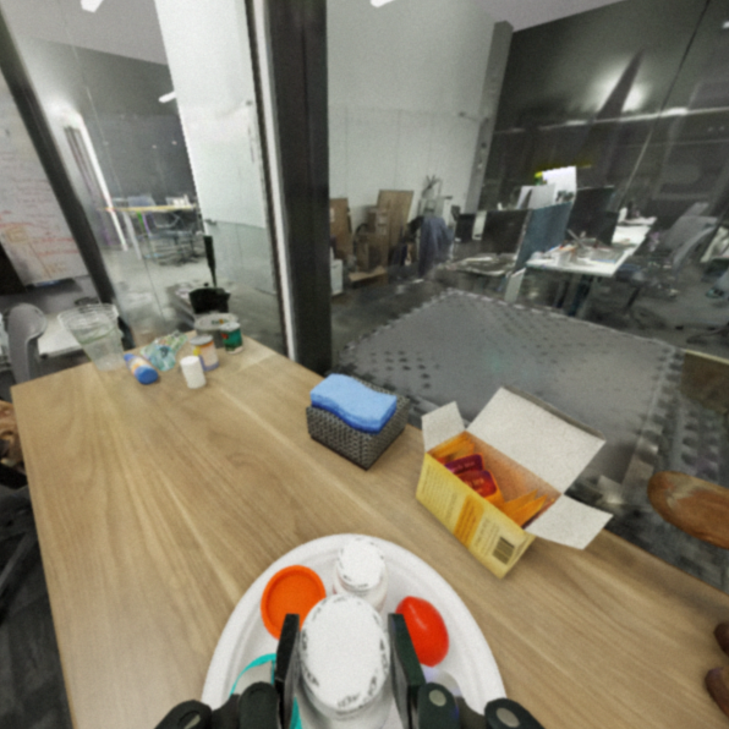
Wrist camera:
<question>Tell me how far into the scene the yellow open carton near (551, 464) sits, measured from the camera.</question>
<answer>32.3 cm</answer>
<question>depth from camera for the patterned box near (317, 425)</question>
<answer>42.6 cm</answer>
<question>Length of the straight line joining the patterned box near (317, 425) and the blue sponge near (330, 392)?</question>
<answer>5.3 cm</answer>
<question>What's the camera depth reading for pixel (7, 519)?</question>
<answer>89.1 cm</answer>
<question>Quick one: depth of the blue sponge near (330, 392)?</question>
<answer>42.1 cm</answer>
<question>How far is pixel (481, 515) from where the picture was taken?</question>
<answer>29.8 cm</answer>
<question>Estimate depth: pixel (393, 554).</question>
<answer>29.5 cm</answer>
